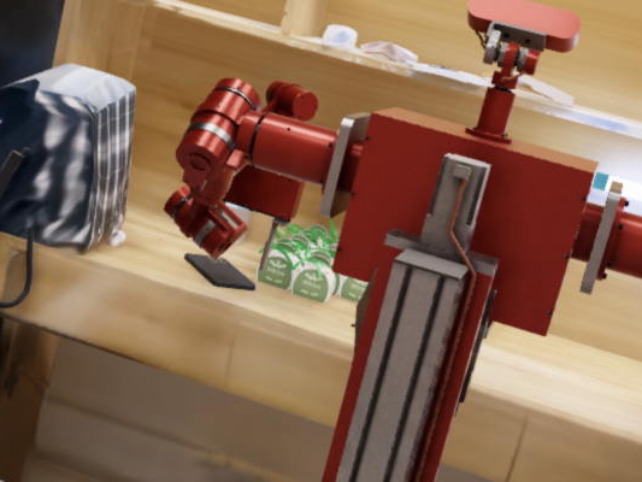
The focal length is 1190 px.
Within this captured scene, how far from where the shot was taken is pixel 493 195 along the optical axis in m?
1.56

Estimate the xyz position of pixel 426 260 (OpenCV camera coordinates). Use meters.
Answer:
(0.127, 0.024, 1.428)

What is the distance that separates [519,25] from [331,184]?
331mm

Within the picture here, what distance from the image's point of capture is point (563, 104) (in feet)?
7.25

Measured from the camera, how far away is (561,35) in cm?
158.7

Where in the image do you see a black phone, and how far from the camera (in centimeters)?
(217, 270), 227.6 centimeters

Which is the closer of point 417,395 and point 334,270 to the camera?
point 417,395

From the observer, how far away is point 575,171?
1525 mm

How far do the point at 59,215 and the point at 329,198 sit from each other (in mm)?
722

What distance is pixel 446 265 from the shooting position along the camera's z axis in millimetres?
1428

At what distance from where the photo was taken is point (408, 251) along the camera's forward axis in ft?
4.78

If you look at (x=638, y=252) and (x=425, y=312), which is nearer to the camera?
(x=425, y=312)

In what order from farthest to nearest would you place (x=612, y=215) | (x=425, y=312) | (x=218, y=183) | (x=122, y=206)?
(x=122, y=206) > (x=218, y=183) > (x=612, y=215) > (x=425, y=312)

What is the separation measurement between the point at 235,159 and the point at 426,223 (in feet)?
1.14

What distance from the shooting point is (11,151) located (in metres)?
2.10

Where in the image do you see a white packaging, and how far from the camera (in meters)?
[416, 65], 2.240 meters

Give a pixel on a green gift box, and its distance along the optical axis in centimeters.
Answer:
(312, 275), 227.5 centimeters

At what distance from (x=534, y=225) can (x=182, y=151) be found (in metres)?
0.50

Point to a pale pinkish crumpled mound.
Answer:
[393, 54]

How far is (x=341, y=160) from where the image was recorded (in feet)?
5.30

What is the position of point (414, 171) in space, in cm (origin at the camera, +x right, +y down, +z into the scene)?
(12.5, -9.2, 157.9)
